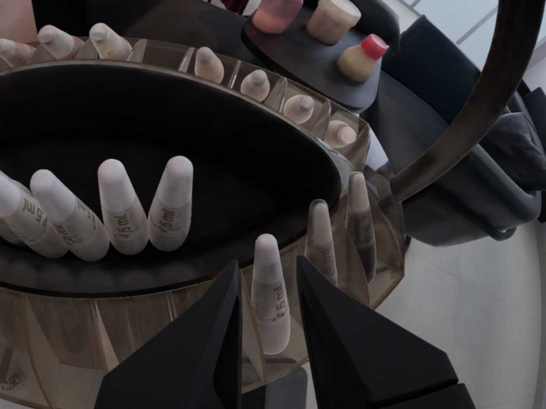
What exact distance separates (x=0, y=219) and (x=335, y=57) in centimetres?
52.9

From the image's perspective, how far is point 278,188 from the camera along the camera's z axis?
203 mm

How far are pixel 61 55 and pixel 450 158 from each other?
0.825 feet

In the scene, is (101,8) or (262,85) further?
(101,8)

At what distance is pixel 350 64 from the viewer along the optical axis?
0.429 metres

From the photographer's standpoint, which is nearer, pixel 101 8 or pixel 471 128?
pixel 471 128

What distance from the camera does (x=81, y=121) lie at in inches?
6.08

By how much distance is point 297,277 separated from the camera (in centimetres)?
11.3

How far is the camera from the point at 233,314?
10.0cm

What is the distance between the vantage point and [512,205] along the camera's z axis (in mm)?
460

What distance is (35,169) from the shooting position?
0.137 m

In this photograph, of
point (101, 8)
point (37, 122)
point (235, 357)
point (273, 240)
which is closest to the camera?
point (235, 357)

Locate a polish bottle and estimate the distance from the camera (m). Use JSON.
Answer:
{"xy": [292, 106], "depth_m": 0.174}

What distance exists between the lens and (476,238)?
26.23 inches

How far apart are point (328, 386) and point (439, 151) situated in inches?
5.57

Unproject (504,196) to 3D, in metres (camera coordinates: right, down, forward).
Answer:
(0.471, -0.017, 0.444)

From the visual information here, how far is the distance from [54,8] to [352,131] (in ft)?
2.008

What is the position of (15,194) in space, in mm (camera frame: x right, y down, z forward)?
(-92, -4, 72)
